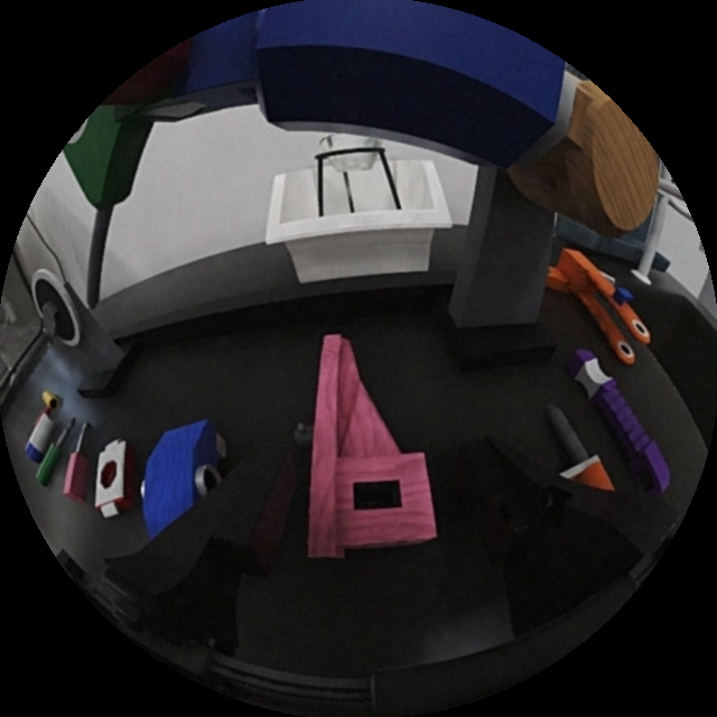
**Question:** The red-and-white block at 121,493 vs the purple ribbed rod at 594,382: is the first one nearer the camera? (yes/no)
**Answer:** Yes.

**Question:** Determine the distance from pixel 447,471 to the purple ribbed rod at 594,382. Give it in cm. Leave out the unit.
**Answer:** 11.0

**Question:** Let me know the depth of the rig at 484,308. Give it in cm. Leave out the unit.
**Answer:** 13.5

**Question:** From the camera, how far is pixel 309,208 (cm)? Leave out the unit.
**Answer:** 28.5

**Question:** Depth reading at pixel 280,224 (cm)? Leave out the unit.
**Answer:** 18.1

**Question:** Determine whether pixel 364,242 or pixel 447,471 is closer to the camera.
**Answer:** pixel 447,471

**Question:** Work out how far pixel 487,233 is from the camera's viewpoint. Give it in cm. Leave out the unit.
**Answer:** 10.2

